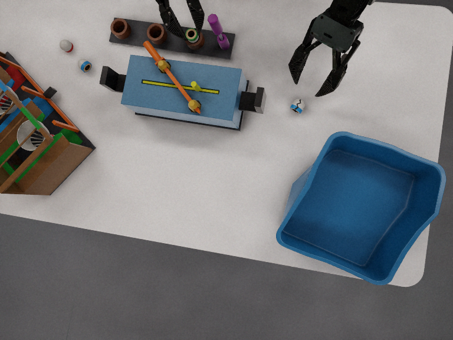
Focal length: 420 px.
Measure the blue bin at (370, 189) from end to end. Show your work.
Actual size ≈ 25.5 cm
Endpoints: (297, 178), (422, 230)
Apparent size = √((422 - 297)² + (230 - 178)²) = 135 px
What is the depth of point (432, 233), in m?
1.598
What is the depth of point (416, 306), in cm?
158.9
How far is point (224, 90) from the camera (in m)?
0.851
